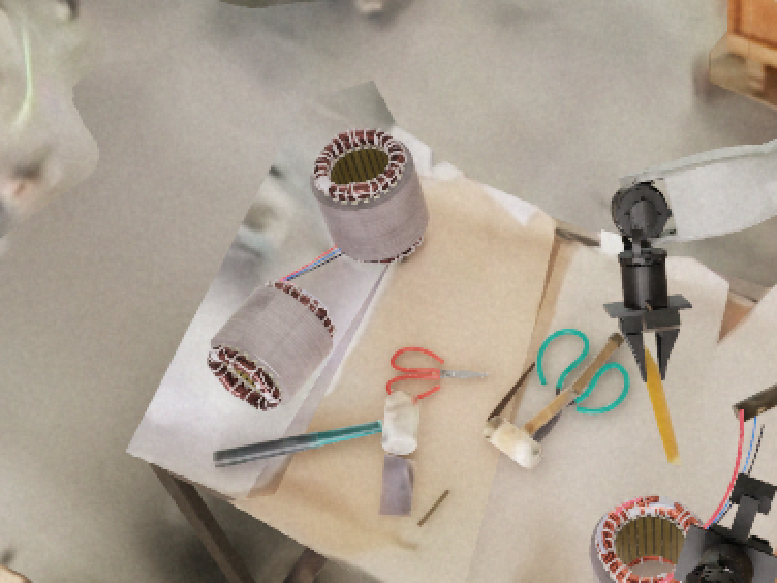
Q1. What would you say the width of the upright stator at (373, 185) is? [m]
A1. 0.16

Q2. Tell me how far into the scene the upright stator at (373, 185) sits, measured from the camera. [m]
A2. 1.85

Q3. Depth reading at the brown cardboard sheet at (461, 302)? [m]
A3. 1.92

